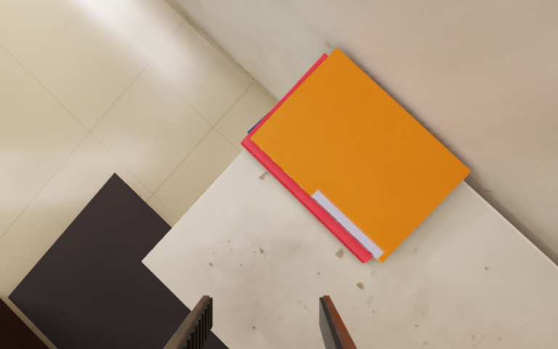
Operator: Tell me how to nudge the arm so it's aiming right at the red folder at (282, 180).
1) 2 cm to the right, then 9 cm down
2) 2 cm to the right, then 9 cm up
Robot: 2
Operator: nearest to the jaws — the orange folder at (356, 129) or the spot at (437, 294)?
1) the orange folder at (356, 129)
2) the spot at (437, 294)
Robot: 1
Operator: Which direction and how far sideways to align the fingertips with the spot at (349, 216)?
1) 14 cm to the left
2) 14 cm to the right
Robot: 2
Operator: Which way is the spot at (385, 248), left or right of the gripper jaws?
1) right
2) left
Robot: 1
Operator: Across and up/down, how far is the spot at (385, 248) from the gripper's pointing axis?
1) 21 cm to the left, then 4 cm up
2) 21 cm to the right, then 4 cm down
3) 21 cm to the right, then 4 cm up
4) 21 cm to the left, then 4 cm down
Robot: 2
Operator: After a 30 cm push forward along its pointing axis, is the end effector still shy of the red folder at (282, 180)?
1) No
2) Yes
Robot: 1
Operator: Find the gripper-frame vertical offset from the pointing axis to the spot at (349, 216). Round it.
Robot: 2 cm up
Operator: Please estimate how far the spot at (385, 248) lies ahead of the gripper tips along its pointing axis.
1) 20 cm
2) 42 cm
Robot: 1
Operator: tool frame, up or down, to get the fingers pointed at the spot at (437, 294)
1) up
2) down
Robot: 2
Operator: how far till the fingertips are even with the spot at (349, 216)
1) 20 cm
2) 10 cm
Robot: 1
